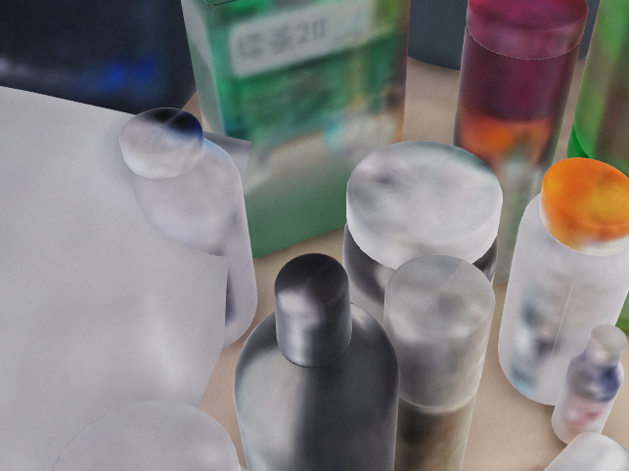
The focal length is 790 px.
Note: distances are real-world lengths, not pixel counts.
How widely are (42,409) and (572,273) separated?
0.184 meters

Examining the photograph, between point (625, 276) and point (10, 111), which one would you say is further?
point (10, 111)

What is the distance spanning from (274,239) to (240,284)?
2.23 inches

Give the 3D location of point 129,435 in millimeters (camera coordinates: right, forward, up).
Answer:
(-44, 195, -48)

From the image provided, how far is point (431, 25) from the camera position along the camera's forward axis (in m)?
0.504

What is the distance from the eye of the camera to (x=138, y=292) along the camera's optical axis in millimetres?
295

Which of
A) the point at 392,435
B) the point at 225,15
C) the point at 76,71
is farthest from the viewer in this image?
the point at 76,71

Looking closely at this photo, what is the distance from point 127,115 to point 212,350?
0.329 feet

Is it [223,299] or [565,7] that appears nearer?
[565,7]

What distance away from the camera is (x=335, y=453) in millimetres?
219

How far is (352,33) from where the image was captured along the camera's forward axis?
0.341m

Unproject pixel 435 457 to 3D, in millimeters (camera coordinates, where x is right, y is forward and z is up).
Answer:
(42, 270, -77)

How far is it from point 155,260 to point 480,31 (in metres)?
0.153

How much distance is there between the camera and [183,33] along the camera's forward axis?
1.410 ft

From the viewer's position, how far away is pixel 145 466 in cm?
18.8

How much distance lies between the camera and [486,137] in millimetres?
329

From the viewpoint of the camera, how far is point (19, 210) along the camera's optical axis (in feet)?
0.924
